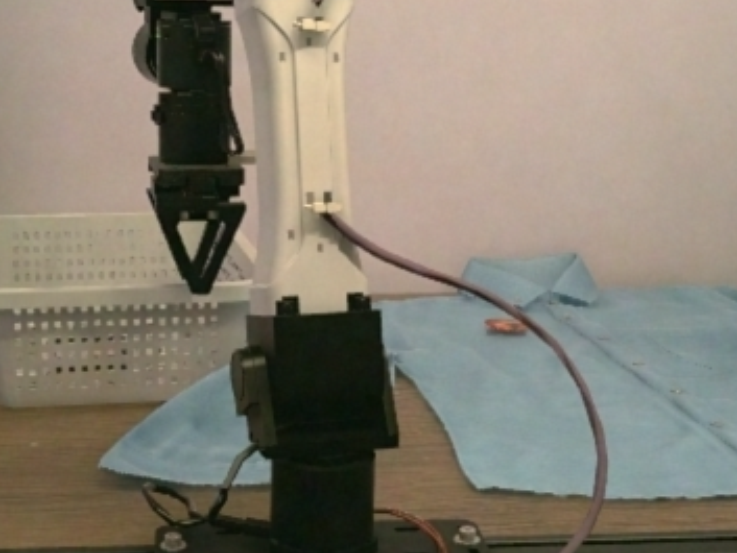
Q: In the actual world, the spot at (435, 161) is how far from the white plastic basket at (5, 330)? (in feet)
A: 2.1 feet
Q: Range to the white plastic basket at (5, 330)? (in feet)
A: 3.7 feet
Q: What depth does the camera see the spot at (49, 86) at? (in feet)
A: 5.1 feet
